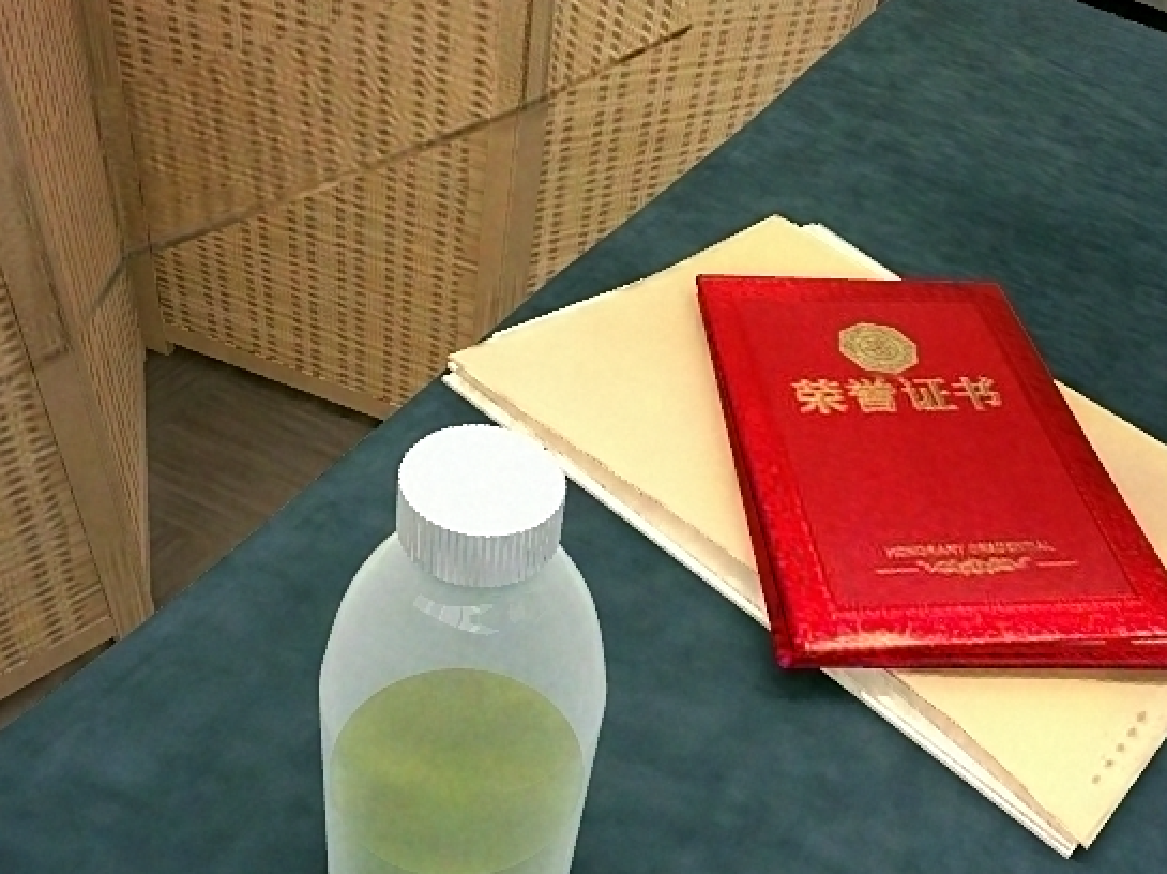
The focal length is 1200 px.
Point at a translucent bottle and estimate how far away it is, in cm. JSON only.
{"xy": [482, 712], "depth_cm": 23.0}
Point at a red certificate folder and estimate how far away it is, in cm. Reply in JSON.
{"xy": [975, 457], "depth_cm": 48.2}
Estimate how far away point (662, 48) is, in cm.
129.0
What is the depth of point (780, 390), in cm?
48.7
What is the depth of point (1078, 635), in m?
0.42
